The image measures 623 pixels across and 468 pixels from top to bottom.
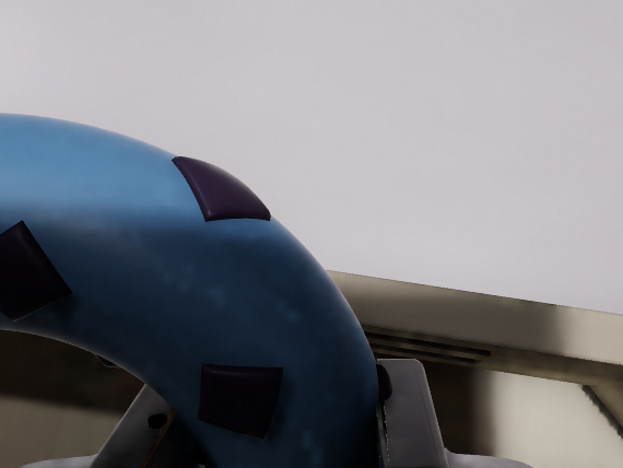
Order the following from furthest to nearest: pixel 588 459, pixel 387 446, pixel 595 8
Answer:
1. pixel 595 8
2. pixel 588 459
3. pixel 387 446

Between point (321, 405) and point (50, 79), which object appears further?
point (50, 79)

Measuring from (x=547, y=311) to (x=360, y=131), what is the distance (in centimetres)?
8.2

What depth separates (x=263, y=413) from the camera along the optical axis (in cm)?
8.6

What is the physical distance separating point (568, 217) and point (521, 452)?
5.8cm

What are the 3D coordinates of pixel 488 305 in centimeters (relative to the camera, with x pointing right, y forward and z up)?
(3.0, 13.0, -1.2)

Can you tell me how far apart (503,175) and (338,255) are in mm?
46

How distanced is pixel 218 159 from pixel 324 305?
111 mm

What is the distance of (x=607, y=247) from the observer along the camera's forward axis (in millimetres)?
185

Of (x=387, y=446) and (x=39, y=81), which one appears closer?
(x=387, y=446)

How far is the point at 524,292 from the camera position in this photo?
0.602ft

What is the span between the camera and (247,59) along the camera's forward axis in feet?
0.662

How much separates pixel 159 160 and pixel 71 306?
19 mm

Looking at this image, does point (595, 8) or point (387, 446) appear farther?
point (595, 8)

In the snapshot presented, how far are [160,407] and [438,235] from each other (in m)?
0.106

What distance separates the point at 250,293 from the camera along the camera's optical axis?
0.279 ft

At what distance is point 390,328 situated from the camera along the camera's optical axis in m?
0.130

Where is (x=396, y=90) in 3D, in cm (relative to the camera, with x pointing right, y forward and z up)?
(2.2, 19.7, 3.7)

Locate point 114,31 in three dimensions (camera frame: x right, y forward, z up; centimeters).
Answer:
(-5.2, 20.6, 5.4)

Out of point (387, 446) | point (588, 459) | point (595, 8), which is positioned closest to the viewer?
point (387, 446)

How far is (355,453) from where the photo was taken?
9.4cm

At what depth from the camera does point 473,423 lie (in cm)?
17.4

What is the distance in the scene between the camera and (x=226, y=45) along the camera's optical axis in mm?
203
